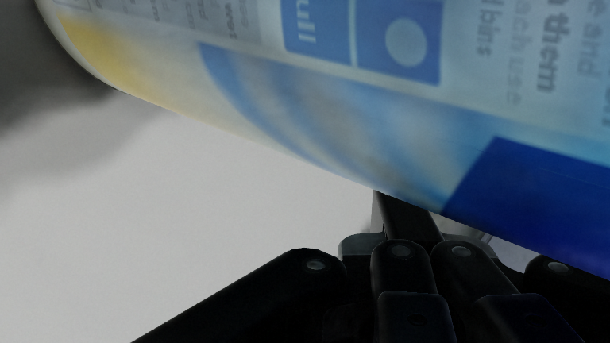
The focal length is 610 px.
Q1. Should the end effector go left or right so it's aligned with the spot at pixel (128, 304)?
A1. Left.

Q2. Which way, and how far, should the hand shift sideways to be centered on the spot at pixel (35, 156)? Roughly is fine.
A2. Left: 11 centimeters.

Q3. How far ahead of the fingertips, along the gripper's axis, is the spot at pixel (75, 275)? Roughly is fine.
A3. 4 centimeters.

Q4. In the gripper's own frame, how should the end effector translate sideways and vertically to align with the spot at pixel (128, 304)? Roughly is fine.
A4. Left: 9 centimeters and down: 7 centimeters.

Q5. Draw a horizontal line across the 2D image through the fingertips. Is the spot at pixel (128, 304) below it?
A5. Yes.

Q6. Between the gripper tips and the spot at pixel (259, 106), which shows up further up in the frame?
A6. The spot at pixel (259, 106).

